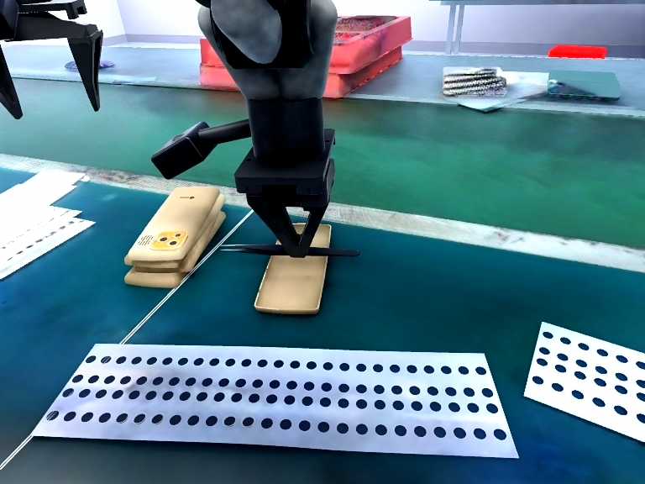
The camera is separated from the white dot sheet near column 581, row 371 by 11.5 in.
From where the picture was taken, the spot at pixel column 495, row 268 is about 15.6 in away.
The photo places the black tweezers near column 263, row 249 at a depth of 15.5 in.
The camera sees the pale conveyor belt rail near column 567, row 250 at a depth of 16.3 in.
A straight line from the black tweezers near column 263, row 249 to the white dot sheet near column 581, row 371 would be 10.6 in long.
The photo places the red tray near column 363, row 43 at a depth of 35.7 in.
